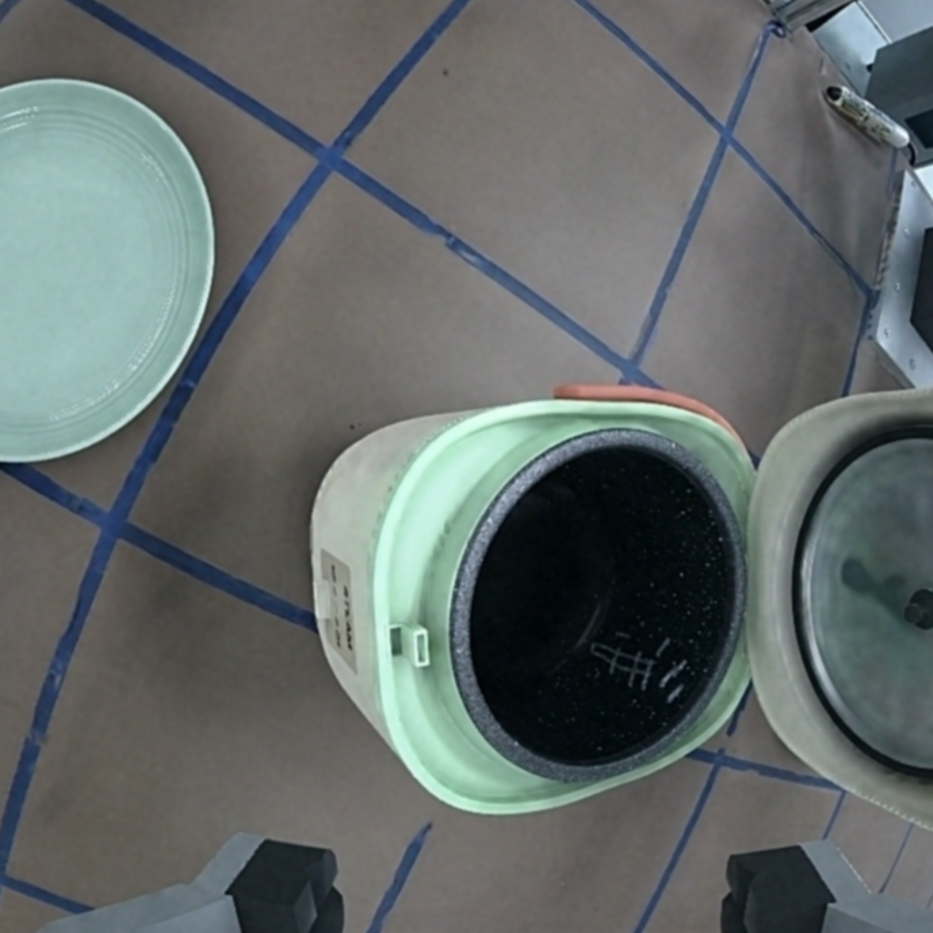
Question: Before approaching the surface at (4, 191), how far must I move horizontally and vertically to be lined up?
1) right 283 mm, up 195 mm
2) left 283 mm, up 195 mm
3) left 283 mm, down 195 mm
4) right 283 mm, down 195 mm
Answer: 2

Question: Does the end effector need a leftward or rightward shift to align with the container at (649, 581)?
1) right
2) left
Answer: 1

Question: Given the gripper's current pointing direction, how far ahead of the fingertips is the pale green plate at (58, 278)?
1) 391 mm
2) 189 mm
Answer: 2

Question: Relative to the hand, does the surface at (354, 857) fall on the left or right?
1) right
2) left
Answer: 2

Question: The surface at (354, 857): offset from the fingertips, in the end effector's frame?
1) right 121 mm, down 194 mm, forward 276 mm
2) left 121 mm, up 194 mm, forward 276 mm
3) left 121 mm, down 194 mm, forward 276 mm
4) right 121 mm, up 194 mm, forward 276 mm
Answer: 3

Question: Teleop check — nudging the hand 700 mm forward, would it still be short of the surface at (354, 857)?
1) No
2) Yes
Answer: 1

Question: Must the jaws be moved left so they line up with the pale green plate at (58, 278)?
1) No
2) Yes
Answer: 2

